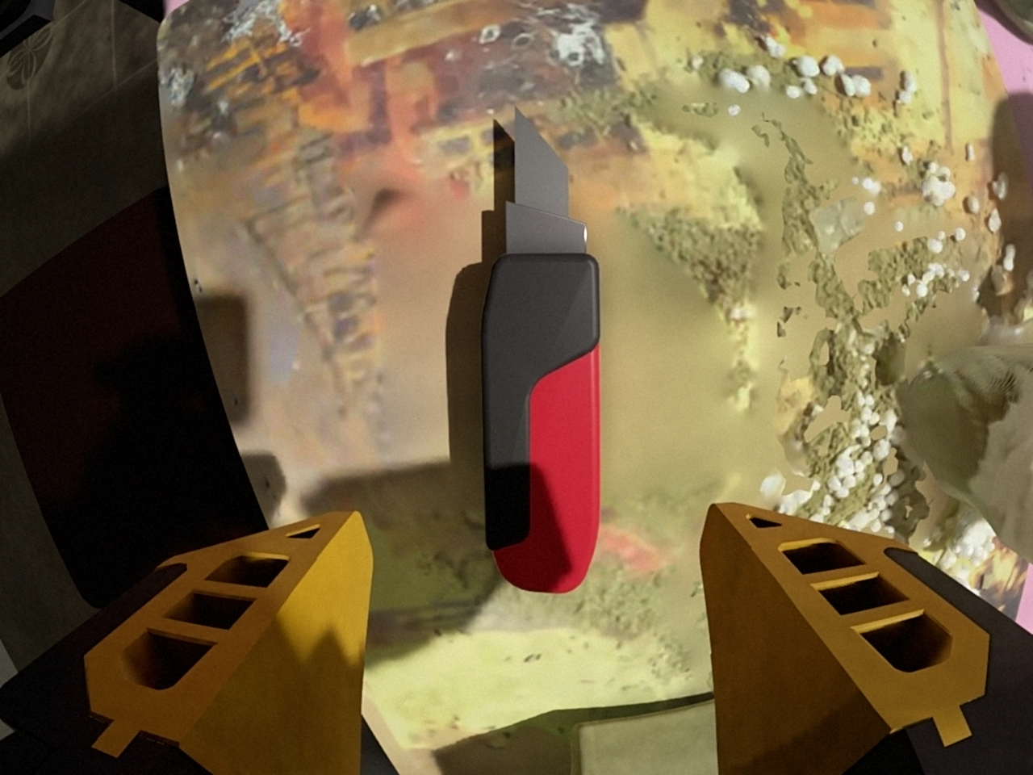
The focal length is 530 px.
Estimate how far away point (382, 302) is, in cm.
14.9
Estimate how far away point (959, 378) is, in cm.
12.7
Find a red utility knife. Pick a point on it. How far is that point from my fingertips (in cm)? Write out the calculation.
Where the fingertips would meet: at (535, 527), depth ≈ 9.4 cm
Red utility knife: at (527, 423), depth ≈ 13.7 cm
Forward = object depth - fingertip depth = 13.7 - 9.4 = 4.3 cm
Right of the fingertips ≈ -0.1 cm
Down from the fingertips ≈ -1.6 cm
Total distance = √(forward² + right² + down²) = √(4.3² + (-0.1)² + (-1.6)²) = 4.6 cm
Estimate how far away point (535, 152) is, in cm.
13.0
